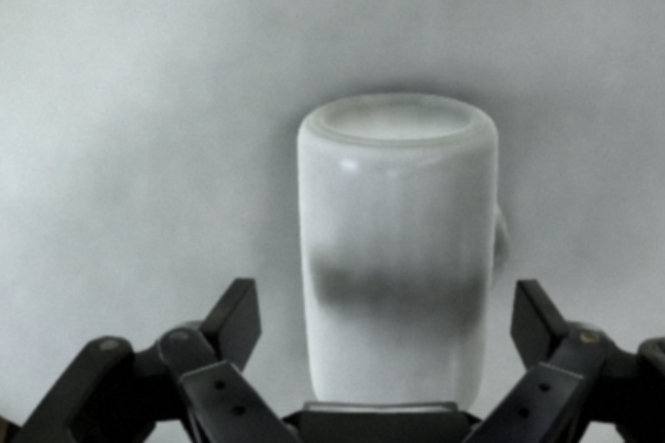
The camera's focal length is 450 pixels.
move needed by the fingertips to reach point (624, 333), gripper frame
Right by 21.7cm, down by 13.5cm, forward by 17.7cm
How much do the fingers need to go left or right to get in line with point (290, 63)?
Left by 3.7cm
Is moving up or moving down in the wrist cam view what aims the gripper at point (290, 63)?
Up
Robot, how far forward along the gripper's pointing direction is point (290, 63) from your fingertips?
3.0cm
